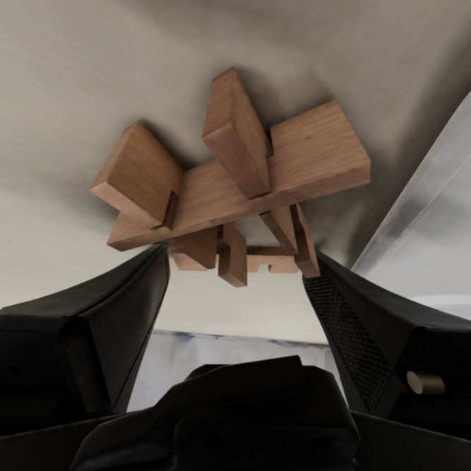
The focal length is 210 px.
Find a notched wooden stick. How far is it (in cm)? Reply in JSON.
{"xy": [248, 153], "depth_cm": 3.8}
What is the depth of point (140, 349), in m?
0.083
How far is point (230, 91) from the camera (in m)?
0.040
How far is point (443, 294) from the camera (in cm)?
16.9
